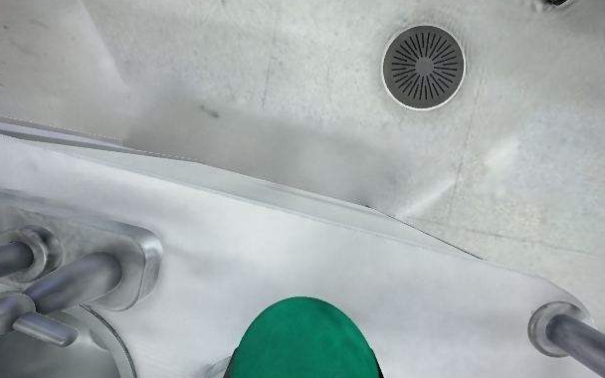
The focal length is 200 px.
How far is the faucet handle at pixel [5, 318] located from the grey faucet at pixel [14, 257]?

about 2.3 inches

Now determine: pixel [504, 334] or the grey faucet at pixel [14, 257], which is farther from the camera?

pixel [504, 334]

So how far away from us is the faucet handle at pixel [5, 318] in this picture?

about 3.6 inches

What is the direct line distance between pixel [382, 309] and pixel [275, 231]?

about 4.1 inches

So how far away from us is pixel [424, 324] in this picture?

about 6.1 inches

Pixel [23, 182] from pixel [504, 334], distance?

about 15.2 inches

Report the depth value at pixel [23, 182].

about 6.1 inches

